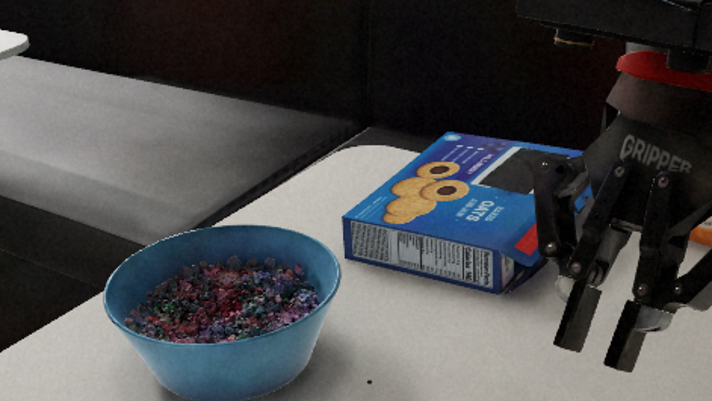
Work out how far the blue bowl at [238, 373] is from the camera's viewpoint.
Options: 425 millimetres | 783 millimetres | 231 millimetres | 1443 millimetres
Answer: 783 millimetres
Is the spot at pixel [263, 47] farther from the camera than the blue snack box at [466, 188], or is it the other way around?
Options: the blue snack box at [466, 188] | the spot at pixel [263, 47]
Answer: the spot at pixel [263, 47]
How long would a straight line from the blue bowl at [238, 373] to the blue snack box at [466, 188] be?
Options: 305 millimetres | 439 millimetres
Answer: 305 millimetres
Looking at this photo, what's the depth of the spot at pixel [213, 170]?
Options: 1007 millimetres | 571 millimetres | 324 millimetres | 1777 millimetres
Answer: 1777 millimetres
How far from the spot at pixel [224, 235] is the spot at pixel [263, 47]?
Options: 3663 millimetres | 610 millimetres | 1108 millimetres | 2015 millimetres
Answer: 1108 millimetres
